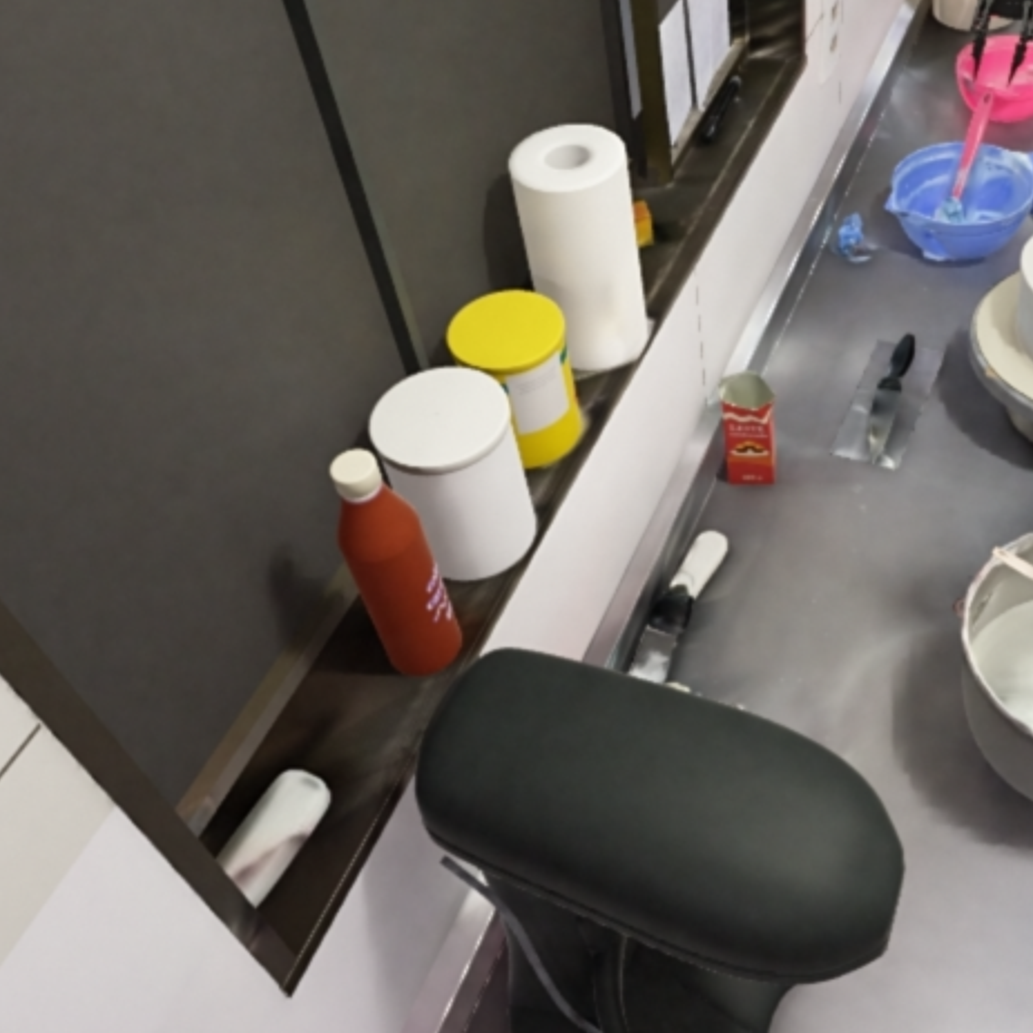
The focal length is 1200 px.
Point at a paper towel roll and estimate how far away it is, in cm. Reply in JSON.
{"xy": [596, 266], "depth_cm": 106.0}
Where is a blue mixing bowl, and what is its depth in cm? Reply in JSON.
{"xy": [920, 184], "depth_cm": 175.0}
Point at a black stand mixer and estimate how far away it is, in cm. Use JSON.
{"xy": [643, 922], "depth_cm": 73.0}
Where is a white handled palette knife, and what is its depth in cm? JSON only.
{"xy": [708, 554], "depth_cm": 134.4}
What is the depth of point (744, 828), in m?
0.712
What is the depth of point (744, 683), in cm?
125.8
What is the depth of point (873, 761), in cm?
118.6
